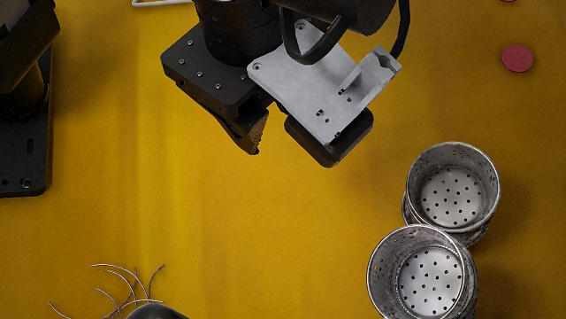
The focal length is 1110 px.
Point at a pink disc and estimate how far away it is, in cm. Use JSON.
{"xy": [515, 53], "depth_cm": 104.0}
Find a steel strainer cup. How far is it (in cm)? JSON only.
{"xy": [477, 170], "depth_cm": 91.2}
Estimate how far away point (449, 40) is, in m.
1.050
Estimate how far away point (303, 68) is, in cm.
66.0
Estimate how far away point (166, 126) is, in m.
0.998
